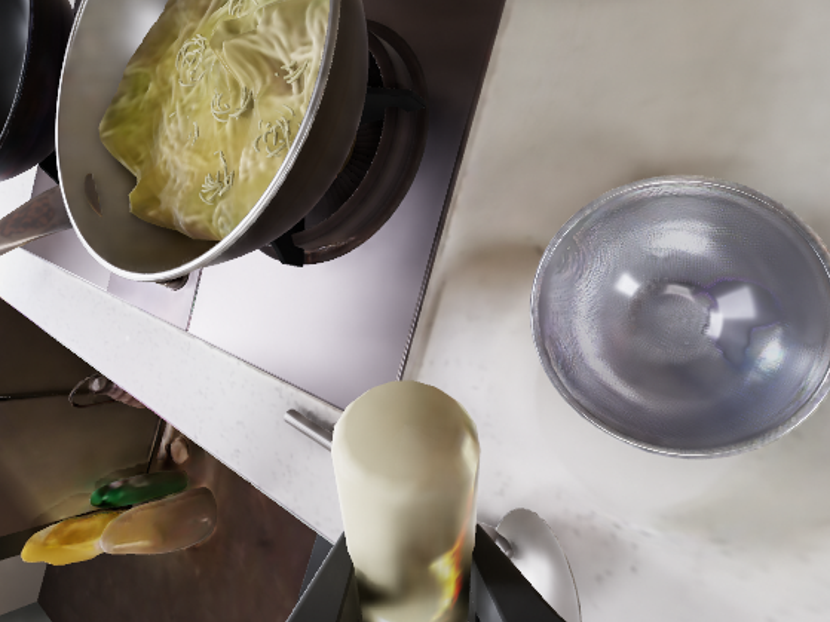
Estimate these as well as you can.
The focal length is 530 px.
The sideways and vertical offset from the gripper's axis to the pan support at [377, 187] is 1 cm to the left and 3 cm up.
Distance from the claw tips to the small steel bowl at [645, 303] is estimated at 29 cm.
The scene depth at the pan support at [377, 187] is 43 cm.
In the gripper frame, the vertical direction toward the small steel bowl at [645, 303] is down.
